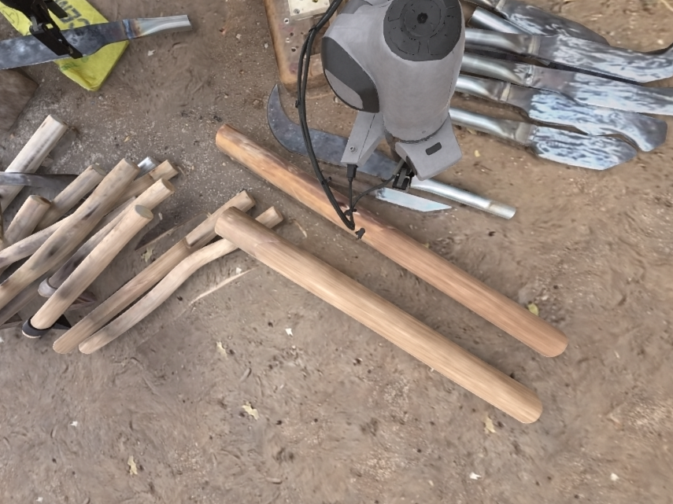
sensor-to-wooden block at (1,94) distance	60.1 centimeters
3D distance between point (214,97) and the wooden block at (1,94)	57.4 centimeters
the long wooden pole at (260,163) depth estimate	54.2 centimeters
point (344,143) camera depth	59.6 centimeters
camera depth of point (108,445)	61.4 centimeters
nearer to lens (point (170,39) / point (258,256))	point (258,256)
